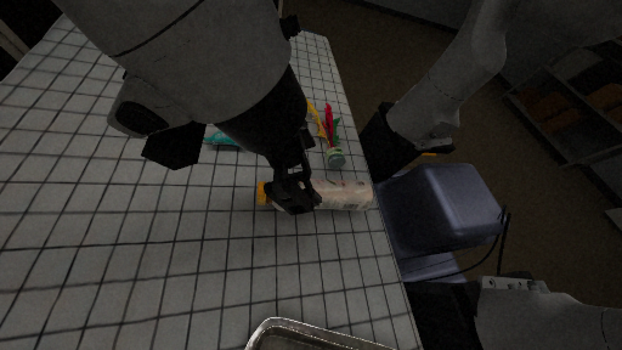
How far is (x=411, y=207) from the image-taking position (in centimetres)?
51.6

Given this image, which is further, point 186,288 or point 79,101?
point 79,101

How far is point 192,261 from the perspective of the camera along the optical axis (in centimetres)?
27.9

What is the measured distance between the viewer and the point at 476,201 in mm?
464

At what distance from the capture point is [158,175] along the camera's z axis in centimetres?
32.5

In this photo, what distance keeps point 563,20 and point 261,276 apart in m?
0.586

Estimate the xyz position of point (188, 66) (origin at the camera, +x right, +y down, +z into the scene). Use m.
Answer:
(-0.054, -0.048, 0.082)

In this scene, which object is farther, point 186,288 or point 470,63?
point 470,63

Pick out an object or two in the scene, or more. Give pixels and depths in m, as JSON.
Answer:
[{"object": "colourful feather shuttlecock", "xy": [337, 157], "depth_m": 0.395}]

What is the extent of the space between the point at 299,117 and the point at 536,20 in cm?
44.2

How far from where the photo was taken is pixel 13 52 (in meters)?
0.585

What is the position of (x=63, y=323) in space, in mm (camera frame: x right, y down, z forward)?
(-294, 177, 219)

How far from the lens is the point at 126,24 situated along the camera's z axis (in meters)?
0.067

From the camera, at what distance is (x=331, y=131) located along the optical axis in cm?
43.7

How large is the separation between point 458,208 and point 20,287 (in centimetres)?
73.5

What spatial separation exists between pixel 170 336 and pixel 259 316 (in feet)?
0.360

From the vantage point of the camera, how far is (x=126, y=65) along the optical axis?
83mm

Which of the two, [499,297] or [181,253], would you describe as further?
[499,297]
